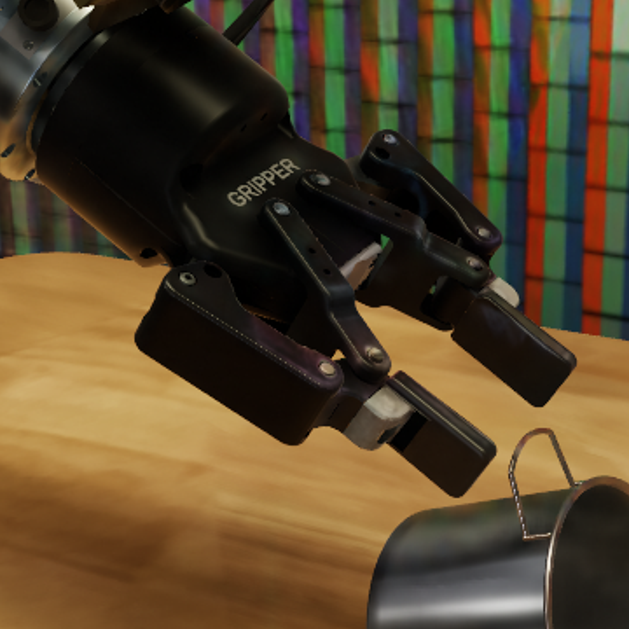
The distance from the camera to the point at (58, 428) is 781 mm.
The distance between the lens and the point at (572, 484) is 515 mm.
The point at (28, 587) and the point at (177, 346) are 232 mm apart.
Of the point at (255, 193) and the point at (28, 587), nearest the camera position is the point at (255, 193).
